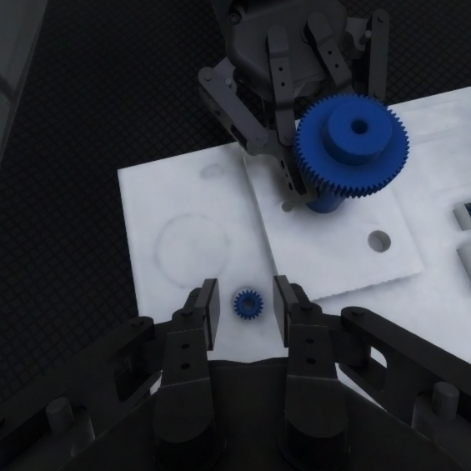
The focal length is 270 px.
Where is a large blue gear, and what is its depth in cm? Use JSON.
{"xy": [347, 153], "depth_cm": 14.1}
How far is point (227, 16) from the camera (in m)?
0.169
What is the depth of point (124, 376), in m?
0.106
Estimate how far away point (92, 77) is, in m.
0.281
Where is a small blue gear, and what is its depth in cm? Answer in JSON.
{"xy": [243, 313], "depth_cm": 20.2}
